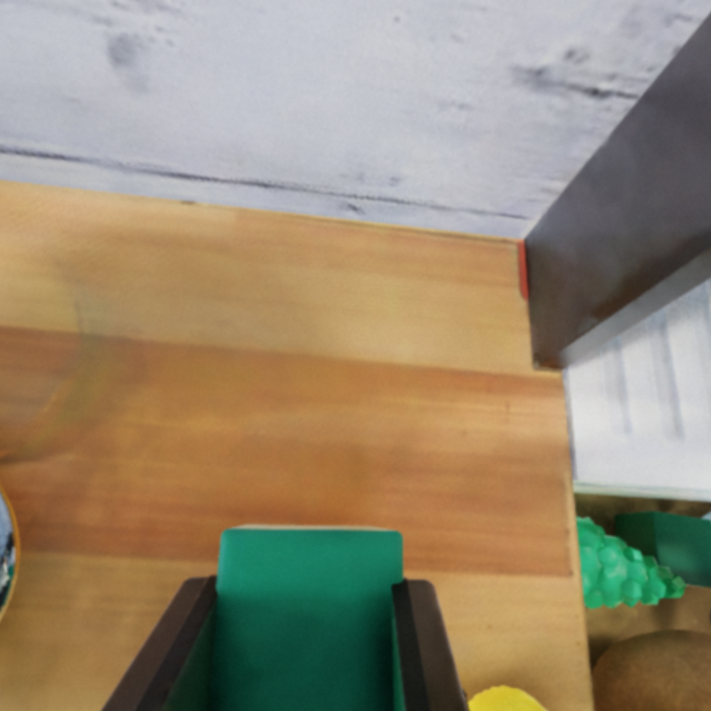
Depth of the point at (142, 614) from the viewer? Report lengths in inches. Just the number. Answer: 4.8
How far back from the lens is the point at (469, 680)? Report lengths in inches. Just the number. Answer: 4.9
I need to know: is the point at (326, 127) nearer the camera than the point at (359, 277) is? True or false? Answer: True
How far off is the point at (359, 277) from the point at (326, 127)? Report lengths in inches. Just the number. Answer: 1.9
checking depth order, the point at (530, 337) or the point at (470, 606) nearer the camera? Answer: point at (470, 606)
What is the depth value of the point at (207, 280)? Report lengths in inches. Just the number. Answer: 6.0
